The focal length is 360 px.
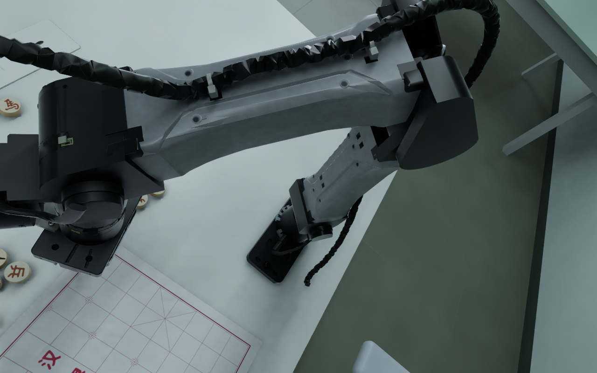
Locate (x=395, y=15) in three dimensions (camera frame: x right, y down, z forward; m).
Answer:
(0.056, -0.099, 0.210)

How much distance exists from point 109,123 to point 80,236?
0.545 feet

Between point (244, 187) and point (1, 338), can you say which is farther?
point (244, 187)

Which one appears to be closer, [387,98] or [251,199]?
[387,98]

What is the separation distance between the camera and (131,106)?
22.0 centimetres

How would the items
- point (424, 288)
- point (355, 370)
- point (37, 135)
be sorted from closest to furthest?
point (37, 135) → point (355, 370) → point (424, 288)

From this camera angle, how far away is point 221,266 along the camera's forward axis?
0.557 meters

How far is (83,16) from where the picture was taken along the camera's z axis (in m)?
0.613

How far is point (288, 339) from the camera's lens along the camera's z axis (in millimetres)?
563

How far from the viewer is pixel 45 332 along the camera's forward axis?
427 millimetres

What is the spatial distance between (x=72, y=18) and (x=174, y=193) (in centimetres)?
34.0

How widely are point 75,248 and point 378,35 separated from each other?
13.10 inches

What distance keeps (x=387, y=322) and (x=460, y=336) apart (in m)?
0.433

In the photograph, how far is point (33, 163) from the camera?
0.253 meters

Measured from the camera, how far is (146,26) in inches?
26.17

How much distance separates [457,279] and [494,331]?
309 mm

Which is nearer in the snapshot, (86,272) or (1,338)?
(86,272)

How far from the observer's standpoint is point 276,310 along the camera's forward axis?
57.1cm

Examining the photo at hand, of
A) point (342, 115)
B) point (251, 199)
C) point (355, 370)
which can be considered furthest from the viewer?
point (355, 370)

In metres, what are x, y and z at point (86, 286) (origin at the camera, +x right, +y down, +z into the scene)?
(-0.269, 0.127, 0.463)

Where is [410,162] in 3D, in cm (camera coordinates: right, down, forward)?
(9.1, -2.0, 29.8)

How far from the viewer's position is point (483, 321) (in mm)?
1827

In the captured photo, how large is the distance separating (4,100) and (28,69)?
70mm
